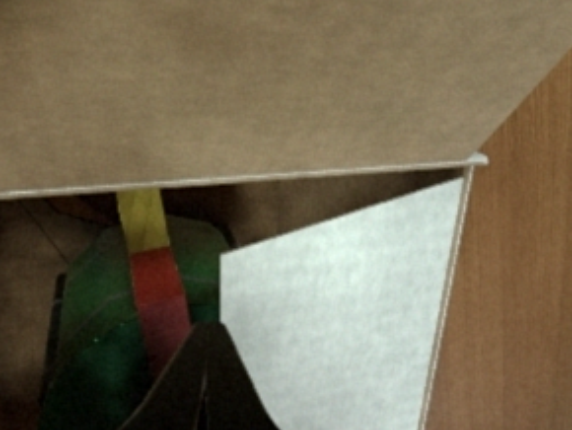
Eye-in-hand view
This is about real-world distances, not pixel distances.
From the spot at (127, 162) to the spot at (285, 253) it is 4 centimetres.
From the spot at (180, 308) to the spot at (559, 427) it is 39 centimetres.
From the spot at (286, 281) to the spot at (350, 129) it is 4 centimetres.
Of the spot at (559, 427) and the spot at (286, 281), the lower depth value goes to the spot at (286, 281).
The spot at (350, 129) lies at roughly 9 centimetres from the camera.
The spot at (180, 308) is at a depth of 13 centimetres.
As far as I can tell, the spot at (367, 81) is 7 centimetres from the camera.
